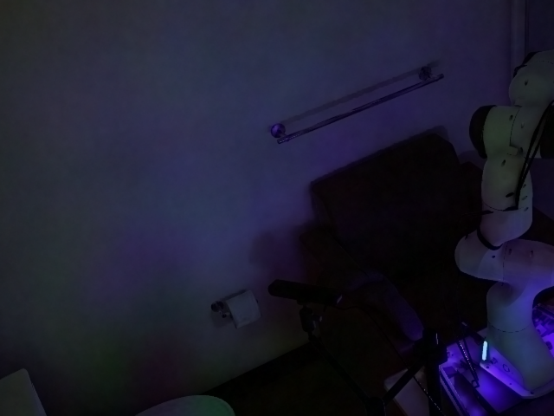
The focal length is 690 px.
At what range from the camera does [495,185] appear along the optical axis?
1520 mm

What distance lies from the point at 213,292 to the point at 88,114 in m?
0.865

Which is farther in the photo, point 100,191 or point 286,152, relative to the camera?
point 286,152

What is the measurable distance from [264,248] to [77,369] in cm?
81.8

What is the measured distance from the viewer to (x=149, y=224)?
7.856 ft

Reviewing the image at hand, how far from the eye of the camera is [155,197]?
2.355 meters

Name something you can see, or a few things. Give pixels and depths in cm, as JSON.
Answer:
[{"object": "toilet paper roll", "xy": [243, 315], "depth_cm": 260.1}, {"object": "grey cloth", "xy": [376, 294], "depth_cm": 220.9}]

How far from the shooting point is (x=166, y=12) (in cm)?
208.7

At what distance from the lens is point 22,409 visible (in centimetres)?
200.5

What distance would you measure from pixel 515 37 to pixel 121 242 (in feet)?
5.475

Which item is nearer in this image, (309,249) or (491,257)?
(491,257)

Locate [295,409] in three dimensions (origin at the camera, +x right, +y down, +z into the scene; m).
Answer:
(0.076, 0.824, 2.844)

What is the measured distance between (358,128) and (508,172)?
3.685 feet

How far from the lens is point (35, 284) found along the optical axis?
7.601ft

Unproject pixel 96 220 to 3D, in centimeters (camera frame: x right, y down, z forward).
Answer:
(-59.8, 4.2, 230.3)

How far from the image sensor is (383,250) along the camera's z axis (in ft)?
8.596

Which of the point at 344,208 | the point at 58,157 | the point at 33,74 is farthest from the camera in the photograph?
the point at 344,208

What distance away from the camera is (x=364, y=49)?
243.8 cm
